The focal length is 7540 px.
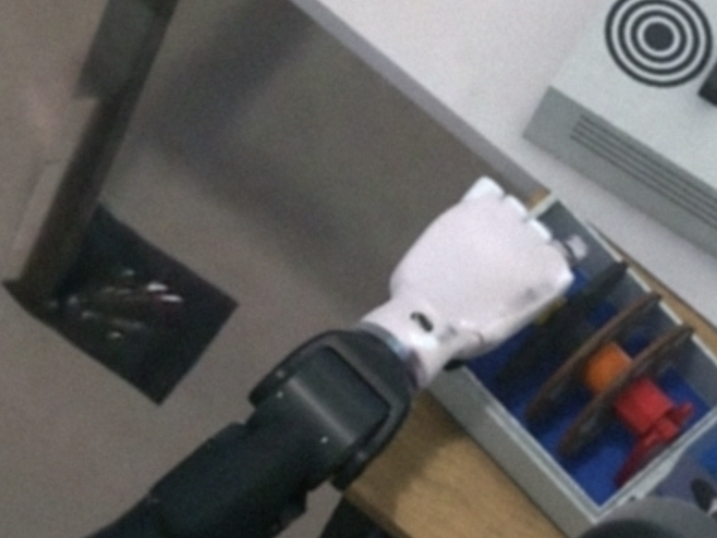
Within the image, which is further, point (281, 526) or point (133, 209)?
point (133, 209)

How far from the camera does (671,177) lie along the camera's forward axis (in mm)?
4574

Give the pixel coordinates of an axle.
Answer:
(564, 323)

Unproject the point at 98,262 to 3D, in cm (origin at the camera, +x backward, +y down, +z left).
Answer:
(-537.6, -0.5, 18.5)

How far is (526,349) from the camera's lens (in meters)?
4.48

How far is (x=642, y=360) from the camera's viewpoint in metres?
4.46

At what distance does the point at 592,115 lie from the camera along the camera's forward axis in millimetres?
4563

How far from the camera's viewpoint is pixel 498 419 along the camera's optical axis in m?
4.51

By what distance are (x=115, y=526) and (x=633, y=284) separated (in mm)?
390

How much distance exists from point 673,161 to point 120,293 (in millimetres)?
893

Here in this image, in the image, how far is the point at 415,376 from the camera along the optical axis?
434.4 centimetres

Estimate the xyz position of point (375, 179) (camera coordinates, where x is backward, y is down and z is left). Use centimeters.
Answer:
(-544.3, -6.5, -1.2)

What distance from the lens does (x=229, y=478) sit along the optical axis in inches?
169.68

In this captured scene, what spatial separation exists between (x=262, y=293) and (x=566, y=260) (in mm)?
993

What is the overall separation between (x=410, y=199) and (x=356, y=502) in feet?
3.04

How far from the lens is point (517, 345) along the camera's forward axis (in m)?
4.57
